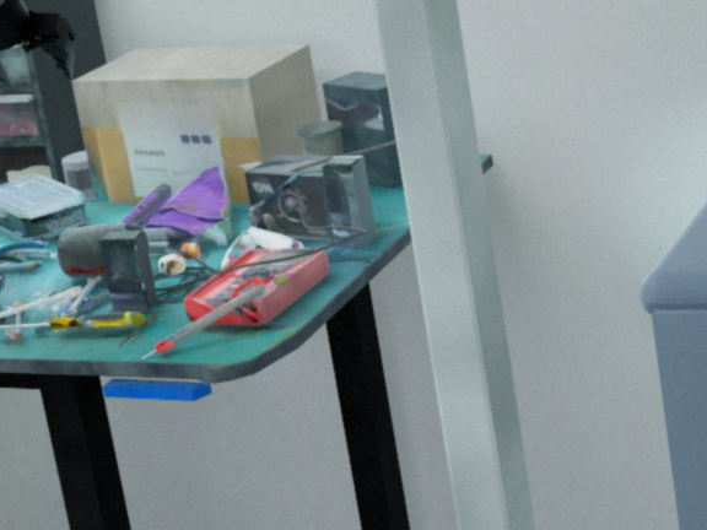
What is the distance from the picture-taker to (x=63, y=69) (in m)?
2.934

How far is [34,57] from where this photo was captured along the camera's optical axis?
11.183ft

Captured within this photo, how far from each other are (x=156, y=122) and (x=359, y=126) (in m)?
0.275

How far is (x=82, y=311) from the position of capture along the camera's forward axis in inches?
117.46

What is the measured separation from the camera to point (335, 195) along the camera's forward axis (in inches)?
119.57

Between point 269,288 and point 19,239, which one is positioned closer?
point 269,288

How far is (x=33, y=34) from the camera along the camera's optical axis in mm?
2883

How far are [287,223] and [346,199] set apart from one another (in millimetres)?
115

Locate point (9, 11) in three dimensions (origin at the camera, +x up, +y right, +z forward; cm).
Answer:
(28.8, -39.1, 285.4)

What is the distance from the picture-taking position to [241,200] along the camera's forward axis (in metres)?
3.309

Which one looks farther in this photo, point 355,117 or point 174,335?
point 355,117

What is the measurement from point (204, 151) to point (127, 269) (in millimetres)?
413

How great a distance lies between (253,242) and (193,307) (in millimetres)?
237

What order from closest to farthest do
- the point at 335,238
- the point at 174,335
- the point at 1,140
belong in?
the point at 174,335 < the point at 335,238 < the point at 1,140

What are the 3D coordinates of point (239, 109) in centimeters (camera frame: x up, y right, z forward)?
(20.2, -14.8, 325.9)

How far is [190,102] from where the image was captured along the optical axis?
329.3cm

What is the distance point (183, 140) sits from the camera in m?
3.321
